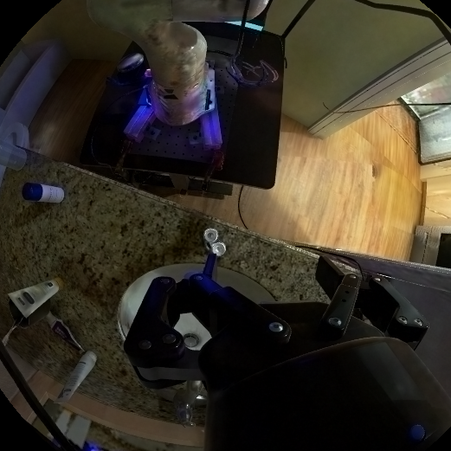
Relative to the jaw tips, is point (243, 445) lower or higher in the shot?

lower

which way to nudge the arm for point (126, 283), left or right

left

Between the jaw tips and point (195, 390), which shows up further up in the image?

the jaw tips

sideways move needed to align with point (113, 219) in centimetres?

28.9cm left

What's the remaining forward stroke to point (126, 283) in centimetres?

18.1cm

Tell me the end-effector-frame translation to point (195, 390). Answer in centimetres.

12.3cm left, 37.2cm down and 7.3cm forward

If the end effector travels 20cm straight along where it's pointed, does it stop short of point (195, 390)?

no

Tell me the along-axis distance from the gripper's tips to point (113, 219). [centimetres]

21.1cm

